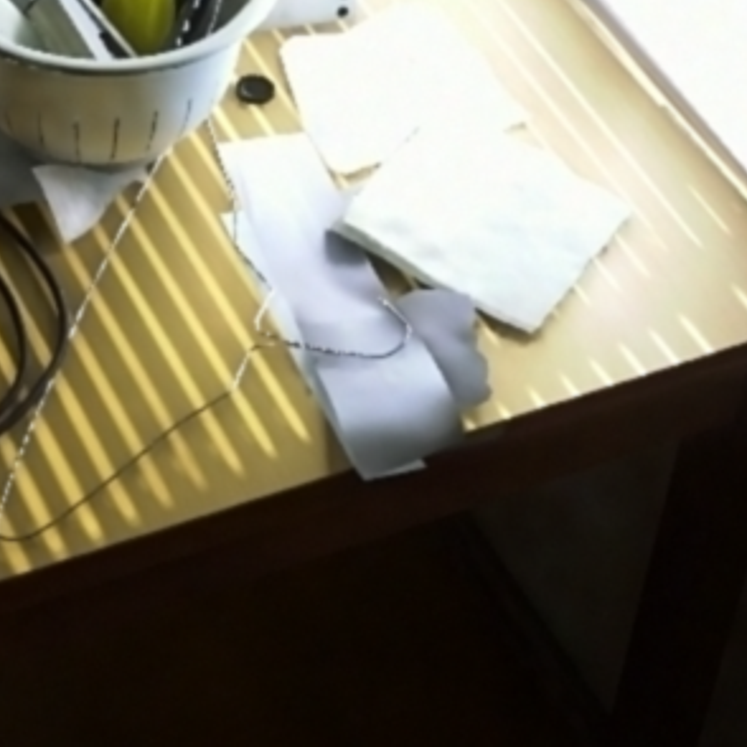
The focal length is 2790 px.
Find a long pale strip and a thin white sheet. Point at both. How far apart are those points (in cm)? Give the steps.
Long pale strip: at (341, 306), depth: about 199.1 cm
Thin white sheet: at (390, 97), depth: about 217.3 cm
Difference across the image: about 15.0 cm
Depth difference = 217.3 - 199.1 = 18.2 cm
Distance = sqrt(difference across the image^2 + depth difference^2) = sqrt(15.0^2 + 18.2^2) = 23.6 cm
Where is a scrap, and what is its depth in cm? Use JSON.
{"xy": [3, 171], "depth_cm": 207.7}
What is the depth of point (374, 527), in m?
1.96
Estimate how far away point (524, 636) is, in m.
2.69
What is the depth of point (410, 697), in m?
2.65
